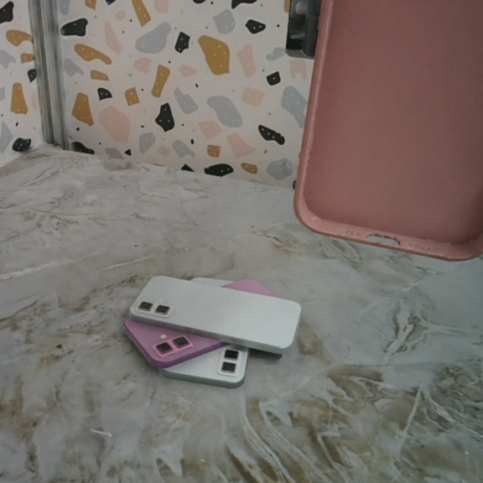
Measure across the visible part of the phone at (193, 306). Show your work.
Physical size ≈ 14.7 cm
Opposite edges: (138, 294), (297, 329)
Size in pixels = √((297 − 138)² + (329 − 294)²) = 163 px
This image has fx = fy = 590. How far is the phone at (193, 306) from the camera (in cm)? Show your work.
Distance = focal length × physical size ÷ size in pixels = 590 × 14.7 ÷ 163 = 53.2 cm
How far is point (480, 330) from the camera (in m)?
0.53
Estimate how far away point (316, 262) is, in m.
0.64
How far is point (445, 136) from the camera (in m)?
0.21
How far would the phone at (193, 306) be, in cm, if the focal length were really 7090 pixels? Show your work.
Distance = focal length × physical size ÷ size in pixels = 7090 × 14.7 ÷ 163 = 639.4 cm
